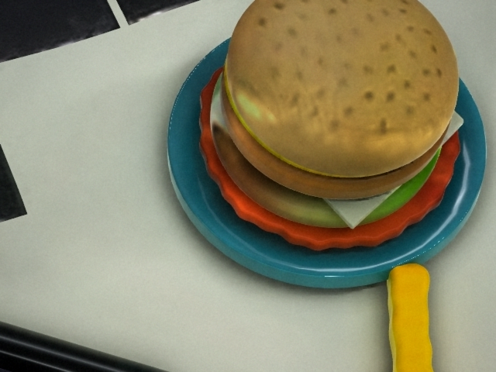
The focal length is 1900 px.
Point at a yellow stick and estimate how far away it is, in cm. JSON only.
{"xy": [405, 357], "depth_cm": 54.7}
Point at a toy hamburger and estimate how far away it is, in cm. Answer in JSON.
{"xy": [361, 98], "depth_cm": 52.9}
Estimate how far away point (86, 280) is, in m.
0.573
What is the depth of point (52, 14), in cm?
62.8
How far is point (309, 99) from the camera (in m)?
0.528
